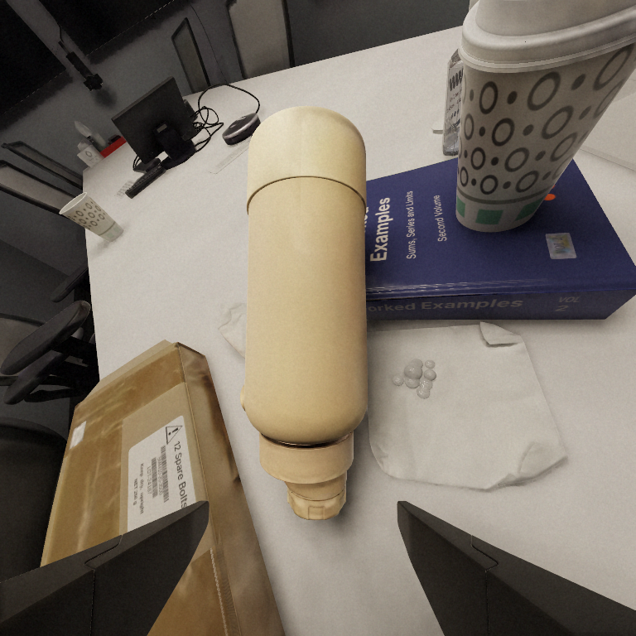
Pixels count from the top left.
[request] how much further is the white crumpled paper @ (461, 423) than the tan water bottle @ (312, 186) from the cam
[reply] roughly 2.9 centimeters
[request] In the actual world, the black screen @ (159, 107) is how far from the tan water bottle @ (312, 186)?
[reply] roughly 107.5 centimeters
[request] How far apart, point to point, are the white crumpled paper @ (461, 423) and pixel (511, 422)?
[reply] roughly 3.0 centimeters
